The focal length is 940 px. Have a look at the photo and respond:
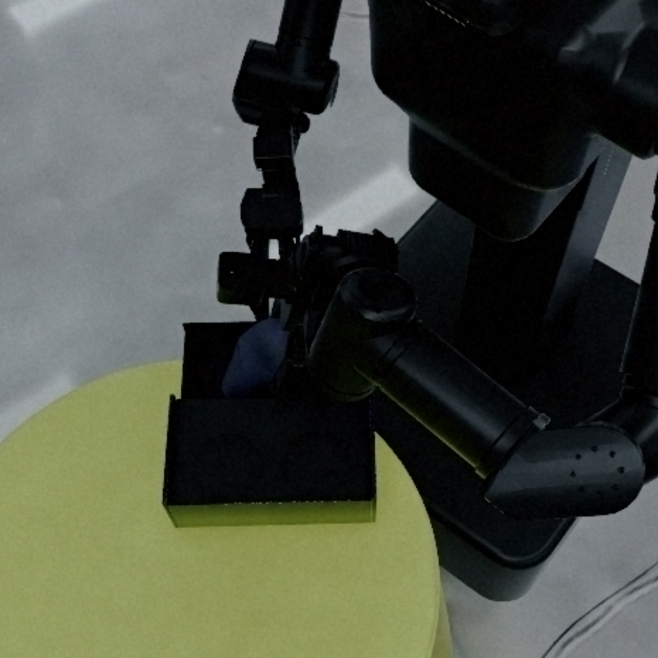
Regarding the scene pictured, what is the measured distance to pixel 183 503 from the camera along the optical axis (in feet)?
3.519

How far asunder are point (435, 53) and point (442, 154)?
17.0 centimetres

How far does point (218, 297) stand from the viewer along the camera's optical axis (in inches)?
38.85

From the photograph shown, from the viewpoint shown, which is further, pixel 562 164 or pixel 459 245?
pixel 459 245

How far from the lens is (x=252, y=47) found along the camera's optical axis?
4.239 feet

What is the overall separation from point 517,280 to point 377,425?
36.2 cm

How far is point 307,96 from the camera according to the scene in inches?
50.51

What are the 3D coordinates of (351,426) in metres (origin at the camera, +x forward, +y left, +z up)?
(1.116, -0.027, -0.117)

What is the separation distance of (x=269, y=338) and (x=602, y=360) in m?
0.783

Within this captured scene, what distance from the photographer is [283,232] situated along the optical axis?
49.75 inches

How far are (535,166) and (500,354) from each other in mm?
768

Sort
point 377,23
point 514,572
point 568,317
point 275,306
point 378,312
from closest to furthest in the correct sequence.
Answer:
point 378,312, point 377,23, point 275,306, point 514,572, point 568,317

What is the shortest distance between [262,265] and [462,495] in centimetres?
71.8

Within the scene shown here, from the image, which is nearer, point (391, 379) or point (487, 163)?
point (391, 379)

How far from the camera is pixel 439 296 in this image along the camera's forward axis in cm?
175.6

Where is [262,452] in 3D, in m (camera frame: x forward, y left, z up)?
(1.103, 0.079, -0.145)

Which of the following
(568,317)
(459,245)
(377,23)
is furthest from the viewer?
(459,245)

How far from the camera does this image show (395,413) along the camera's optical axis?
64.25 inches

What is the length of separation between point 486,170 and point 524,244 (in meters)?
0.395

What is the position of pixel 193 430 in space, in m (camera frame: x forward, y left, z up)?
(1.120, 0.162, -0.122)

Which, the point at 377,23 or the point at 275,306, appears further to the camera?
the point at 275,306

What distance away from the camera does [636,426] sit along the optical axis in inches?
31.19

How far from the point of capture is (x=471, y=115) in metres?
0.915
